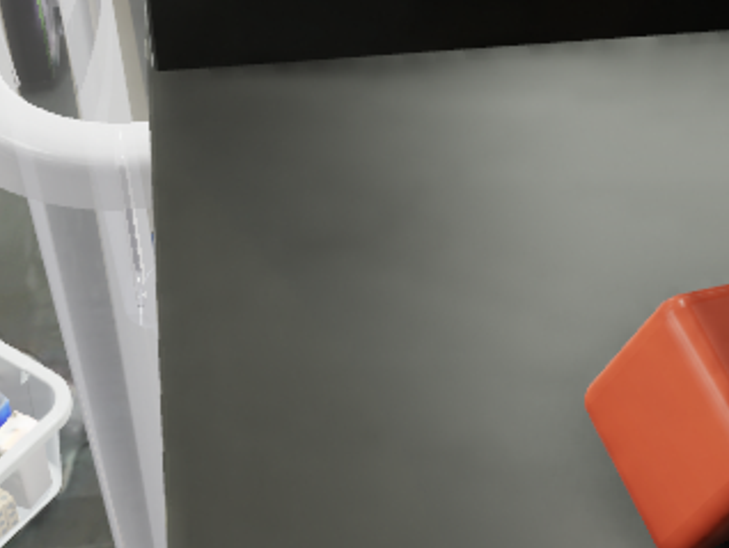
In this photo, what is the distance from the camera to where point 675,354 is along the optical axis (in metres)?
0.196

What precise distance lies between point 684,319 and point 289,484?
54 mm

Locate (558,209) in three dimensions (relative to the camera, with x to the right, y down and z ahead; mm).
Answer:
(28, -9, 249)

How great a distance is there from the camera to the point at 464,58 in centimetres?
27.3

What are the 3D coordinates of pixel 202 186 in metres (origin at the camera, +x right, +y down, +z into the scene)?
(-0.023, -0.013, 0.253)

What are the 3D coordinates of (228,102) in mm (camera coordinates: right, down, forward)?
(-21, -26, 266)

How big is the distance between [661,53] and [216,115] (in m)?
0.072

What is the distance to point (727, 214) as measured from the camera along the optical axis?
24.8 centimetres

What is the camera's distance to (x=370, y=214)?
0.249 meters

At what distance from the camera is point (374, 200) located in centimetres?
25.1

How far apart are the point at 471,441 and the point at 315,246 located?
4.1 centimetres

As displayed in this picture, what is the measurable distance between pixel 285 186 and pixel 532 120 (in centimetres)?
4.0

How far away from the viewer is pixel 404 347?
0.758 ft

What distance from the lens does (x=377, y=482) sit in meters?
0.216

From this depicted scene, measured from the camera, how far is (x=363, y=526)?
0.693 feet

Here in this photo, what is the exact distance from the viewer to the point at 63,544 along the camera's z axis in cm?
174.2
